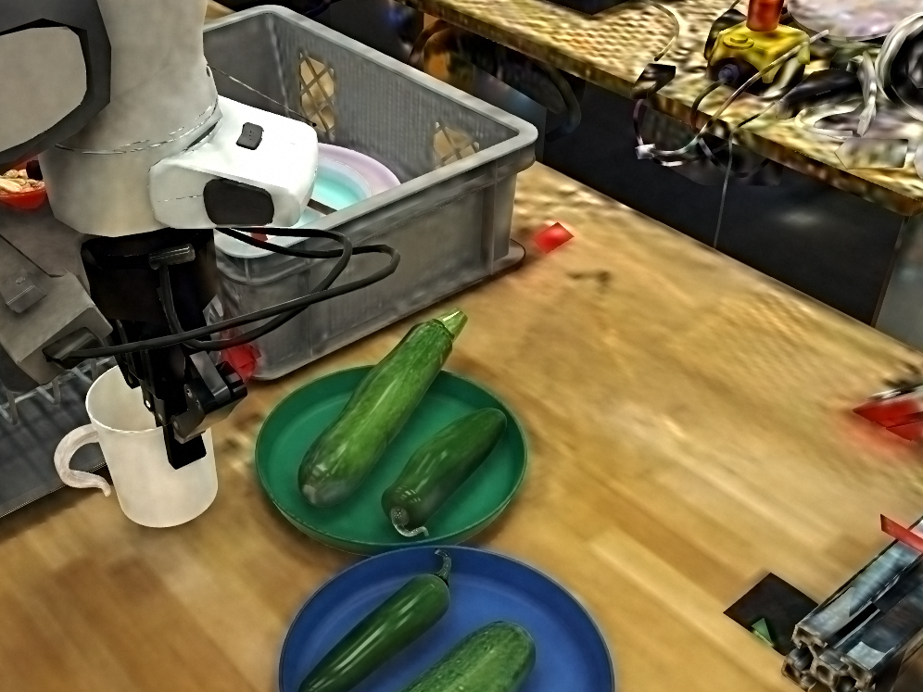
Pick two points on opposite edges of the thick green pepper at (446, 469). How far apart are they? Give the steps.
Actual size ≈ 3.8 cm
Endpoints: (418, 447), (464, 482)
Size in pixels = sqrt((464 - 418)^2 + (482 - 447)^2) = 58 px
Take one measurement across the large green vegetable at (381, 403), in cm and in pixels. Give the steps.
Actual size ≈ 4.2 cm
Endpoints: (357, 385), (405, 422)
Size in pixels = sqrt((405 - 357)^2 + (422 - 385)^2) = 61 px
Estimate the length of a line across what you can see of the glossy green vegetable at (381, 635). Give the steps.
Actual size ≈ 2.8 cm
Endpoints: (364, 617), (398, 653)
Size in pixels = sqrt((398 - 364)^2 + (653 - 617)^2) = 50 px
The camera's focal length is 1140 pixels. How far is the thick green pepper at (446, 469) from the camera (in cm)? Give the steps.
Depth = focal length * actual size / size in pixels = 1140 * 3.8 / 58 = 74.7 cm
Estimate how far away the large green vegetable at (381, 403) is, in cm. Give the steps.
Depth = focal length * actual size / size in pixels = 1140 * 4.2 / 61 = 78.5 cm
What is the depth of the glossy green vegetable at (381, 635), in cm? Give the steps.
Depth = focal length * actual size / size in pixels = 1140 * 2.8 / 50 = 63.8 cm
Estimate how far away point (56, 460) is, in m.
0.674
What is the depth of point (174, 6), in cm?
47.0
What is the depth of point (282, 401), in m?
0.820
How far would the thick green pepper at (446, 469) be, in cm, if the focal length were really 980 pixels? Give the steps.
Depth = focal length * actual size / size in pixels = 980 * 3.8 / 58 = 64.2 cm
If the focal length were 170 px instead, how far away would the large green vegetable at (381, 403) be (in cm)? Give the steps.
Depth = focal length * actual size / size in pixels = 170 * 4.2 / 61 = 11.7 cm
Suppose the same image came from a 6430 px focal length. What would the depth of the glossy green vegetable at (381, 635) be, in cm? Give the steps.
Depth = focal length * actual size / size in pixels = 6430 * 2.8 / 50 = 360.1 cm
